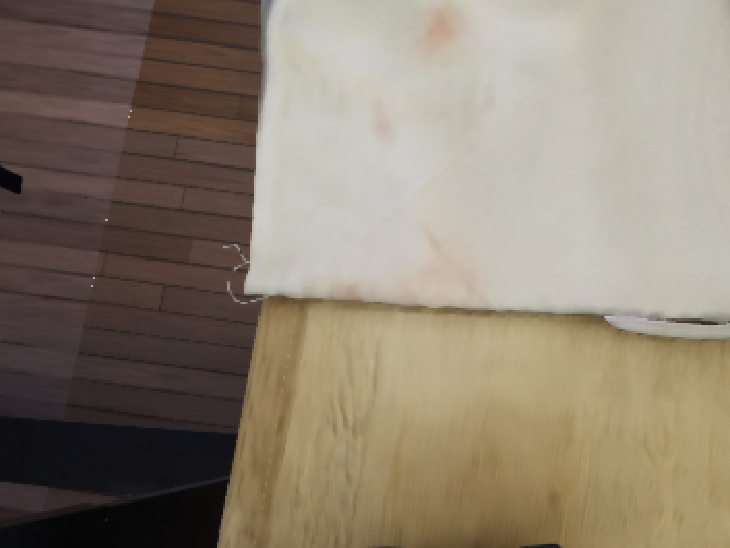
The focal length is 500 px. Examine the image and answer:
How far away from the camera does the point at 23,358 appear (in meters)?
1.283

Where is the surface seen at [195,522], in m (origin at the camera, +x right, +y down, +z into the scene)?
(-0.174, 0.283, 0.573)

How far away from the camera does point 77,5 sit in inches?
59.44

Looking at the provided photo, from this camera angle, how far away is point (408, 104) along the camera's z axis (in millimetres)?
180

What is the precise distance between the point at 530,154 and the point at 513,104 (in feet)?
0.060

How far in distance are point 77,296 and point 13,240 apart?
0.643 feet

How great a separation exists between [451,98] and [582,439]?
0.393ft

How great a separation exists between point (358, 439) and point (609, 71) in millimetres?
147

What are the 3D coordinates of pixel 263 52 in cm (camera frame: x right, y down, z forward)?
(-2.6, -6.9, 19.8)

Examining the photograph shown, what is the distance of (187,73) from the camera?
139.2 cm

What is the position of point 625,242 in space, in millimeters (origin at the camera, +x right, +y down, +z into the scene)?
(86, -10, 149)

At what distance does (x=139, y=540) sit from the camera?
0.491 m

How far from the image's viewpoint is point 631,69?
0.166m

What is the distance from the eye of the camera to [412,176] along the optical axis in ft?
0.570

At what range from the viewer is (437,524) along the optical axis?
141mm

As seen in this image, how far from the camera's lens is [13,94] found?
4.854 ft
